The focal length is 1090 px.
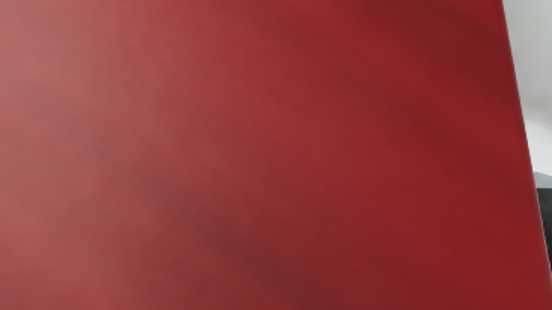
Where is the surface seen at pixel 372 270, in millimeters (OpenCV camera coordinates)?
(7, 9, 84)

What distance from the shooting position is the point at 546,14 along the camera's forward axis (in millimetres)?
175

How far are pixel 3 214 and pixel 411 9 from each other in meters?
0.041

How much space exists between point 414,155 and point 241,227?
0.053 feet

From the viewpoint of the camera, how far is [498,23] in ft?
0.329

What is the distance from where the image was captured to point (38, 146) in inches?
3.62

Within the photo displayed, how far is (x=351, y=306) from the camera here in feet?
0.270

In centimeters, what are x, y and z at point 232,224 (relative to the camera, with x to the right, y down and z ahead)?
(-0.3, 0.6, 8.7)

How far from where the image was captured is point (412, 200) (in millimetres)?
88

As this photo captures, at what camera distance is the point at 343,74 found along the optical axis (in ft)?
0.317

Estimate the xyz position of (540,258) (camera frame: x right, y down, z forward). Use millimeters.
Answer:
(21, 8, 85)

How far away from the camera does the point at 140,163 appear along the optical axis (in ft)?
0.298

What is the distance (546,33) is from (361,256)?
0.331 feet

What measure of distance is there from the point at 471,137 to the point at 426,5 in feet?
0.053

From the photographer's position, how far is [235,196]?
8.9 centimetres

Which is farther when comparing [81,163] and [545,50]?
[545,50]

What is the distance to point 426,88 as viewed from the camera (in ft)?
0.313

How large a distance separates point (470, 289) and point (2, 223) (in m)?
0.037

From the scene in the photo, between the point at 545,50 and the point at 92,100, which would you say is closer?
the point at 92,100
